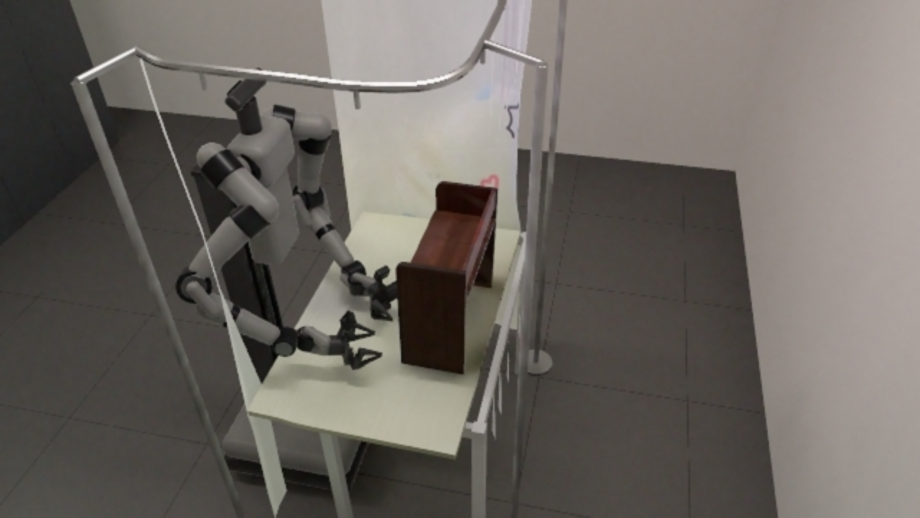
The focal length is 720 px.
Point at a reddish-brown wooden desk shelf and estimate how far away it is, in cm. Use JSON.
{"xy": [466, 215], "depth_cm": 218.1}
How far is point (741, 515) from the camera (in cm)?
252.0
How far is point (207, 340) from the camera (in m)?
3.212
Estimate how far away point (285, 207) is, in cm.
212.2
